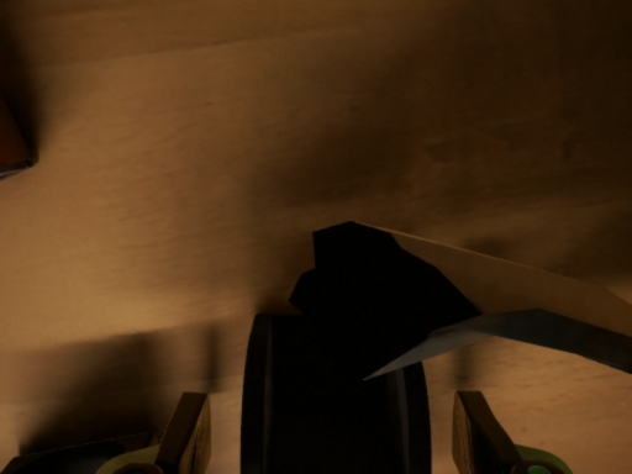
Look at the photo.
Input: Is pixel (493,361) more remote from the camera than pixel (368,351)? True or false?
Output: True
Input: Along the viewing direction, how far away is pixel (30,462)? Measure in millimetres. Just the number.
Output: 177
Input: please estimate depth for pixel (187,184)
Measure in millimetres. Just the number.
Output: 170
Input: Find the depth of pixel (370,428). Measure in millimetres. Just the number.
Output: 172
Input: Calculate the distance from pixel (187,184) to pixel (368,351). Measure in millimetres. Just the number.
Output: 156
